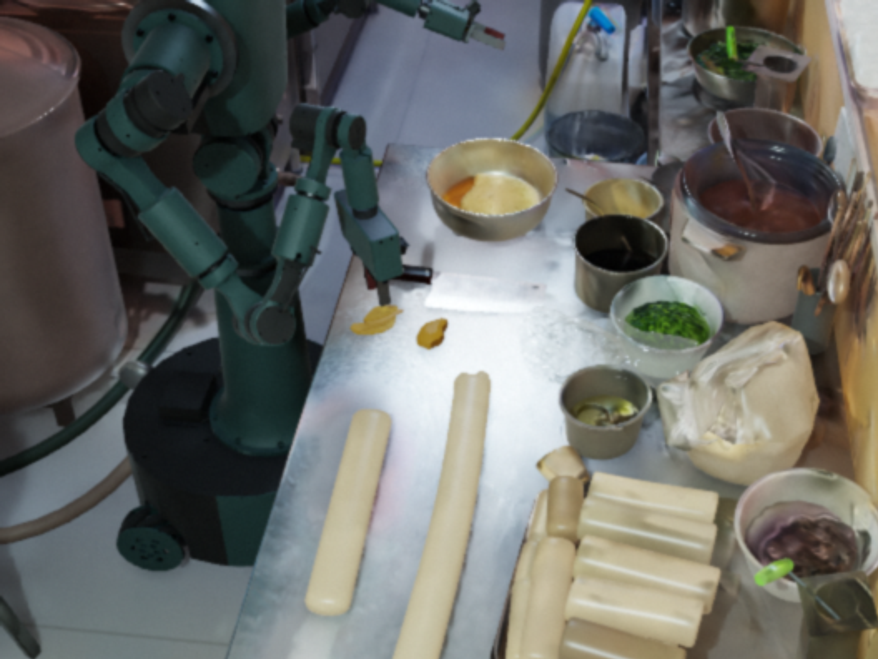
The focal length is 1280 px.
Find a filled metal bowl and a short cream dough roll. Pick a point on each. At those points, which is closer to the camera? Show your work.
Filled metal bowl: pixel (508, 205), depth ~ 215.7 cm
Short cream dough roll: pixel (363, 456), depth ~ 175.1 cm
Comparison: 175.1 < 215.7
Answer: short cream dough roll
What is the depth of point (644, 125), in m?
3.61
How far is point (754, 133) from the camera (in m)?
2.35
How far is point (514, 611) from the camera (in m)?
1.51
